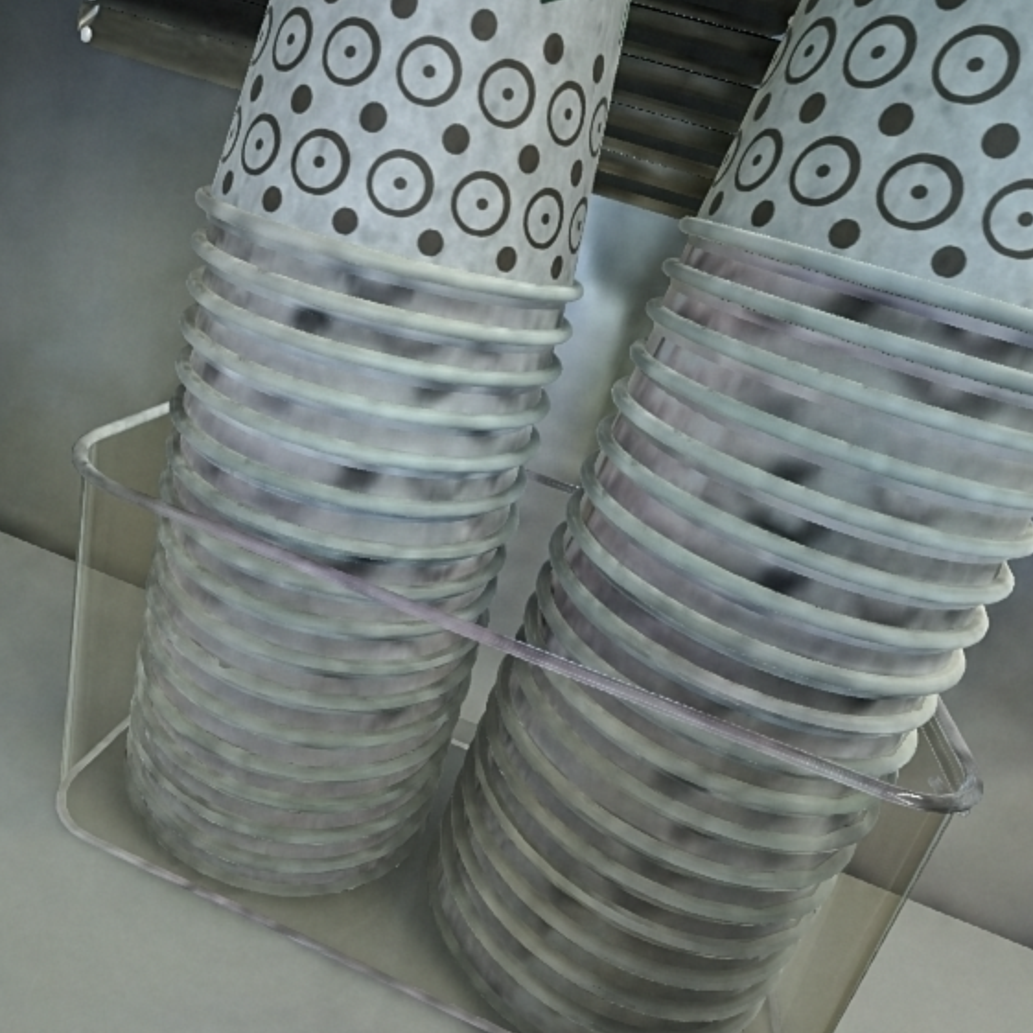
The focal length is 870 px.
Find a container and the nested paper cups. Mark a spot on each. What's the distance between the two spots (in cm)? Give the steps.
Container: pixel (661, 818), depth ≈ 17.1 cm
Nested paper cups: pixel (623, 534), depth ≈ 17.7 cm
Difference in the image plane ≈ 5.5 cm
Depth difference = 17.7 − 17.1 = 0.6 cm
Total distance = √(difference in the image plane² + depth difference²) = √(5.5² + 0.6²) = 5.5 cm
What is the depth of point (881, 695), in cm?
16.2
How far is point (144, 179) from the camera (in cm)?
28.7
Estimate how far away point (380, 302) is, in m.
0.163
